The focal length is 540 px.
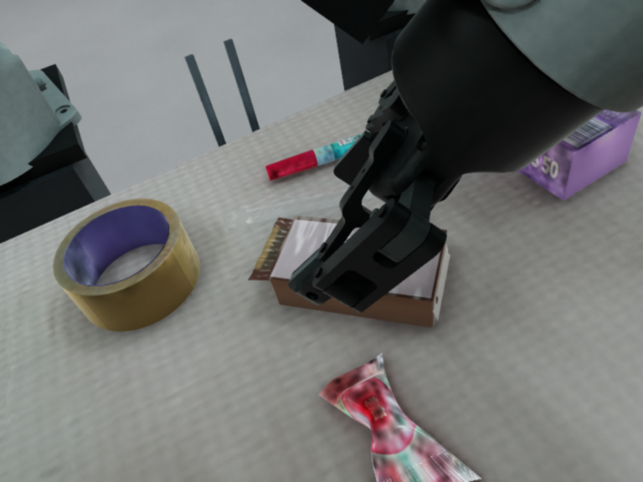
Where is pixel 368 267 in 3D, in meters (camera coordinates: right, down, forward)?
(0.018, 0.010, 0.211)

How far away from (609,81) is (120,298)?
0.998 feet

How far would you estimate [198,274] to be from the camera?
1.331 feet

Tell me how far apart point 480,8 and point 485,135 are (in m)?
0.042

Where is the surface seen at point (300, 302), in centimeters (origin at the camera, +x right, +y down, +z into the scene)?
(-1.4, 4.1, 36.2)

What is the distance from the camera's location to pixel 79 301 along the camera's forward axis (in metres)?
0.363

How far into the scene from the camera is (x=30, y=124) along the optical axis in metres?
0.524

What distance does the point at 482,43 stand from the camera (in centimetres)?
17.2

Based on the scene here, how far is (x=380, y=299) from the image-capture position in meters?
0.333

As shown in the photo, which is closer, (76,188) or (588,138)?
(588,138)

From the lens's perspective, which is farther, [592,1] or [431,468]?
[431,468]

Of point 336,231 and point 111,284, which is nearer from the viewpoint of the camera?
point 336,231

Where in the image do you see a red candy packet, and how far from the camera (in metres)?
[404,460], 0.282 metres

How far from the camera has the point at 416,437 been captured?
0.284m

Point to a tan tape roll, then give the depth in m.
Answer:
(122, 233), 0.424 m

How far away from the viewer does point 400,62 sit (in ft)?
0.661

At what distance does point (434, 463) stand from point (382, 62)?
0.486 metres

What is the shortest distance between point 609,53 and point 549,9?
0.021m

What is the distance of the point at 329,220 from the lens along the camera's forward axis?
1.244ft
